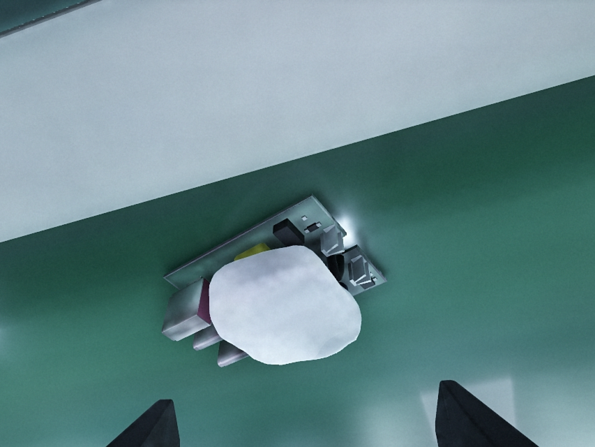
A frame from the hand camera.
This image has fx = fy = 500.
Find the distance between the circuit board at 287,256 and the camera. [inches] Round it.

5

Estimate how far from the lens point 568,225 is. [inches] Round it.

5

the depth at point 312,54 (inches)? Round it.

4

